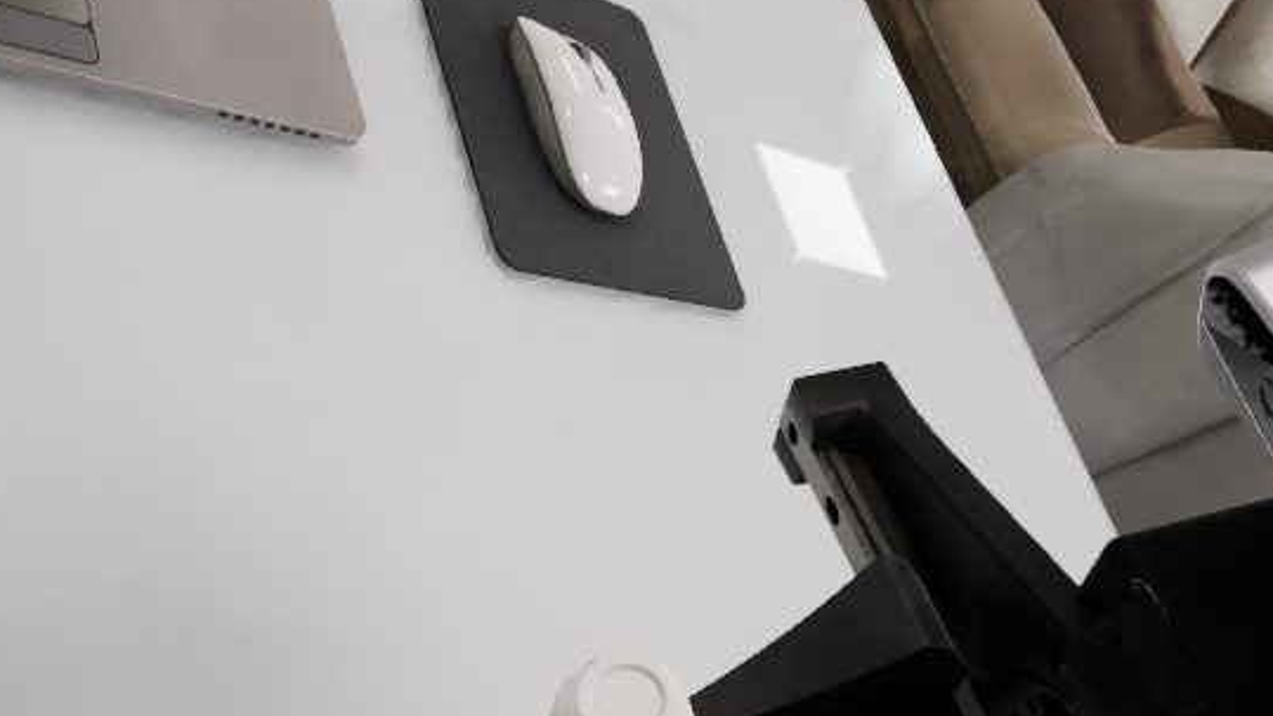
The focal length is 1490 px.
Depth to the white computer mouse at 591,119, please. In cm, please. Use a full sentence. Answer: The white computer mouse at 591,119 has a depth from the camera of 68.4 centimeters.
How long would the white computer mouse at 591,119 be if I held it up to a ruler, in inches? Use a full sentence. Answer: In real life, the white computer mouse at 591,119 is about 3.9 inches long.
